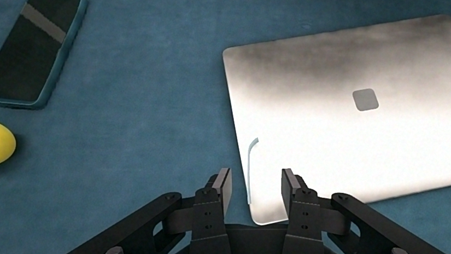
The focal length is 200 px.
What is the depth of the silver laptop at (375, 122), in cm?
24.3
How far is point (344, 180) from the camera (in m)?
0.208
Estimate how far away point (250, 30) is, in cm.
27.2
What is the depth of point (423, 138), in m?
0.219
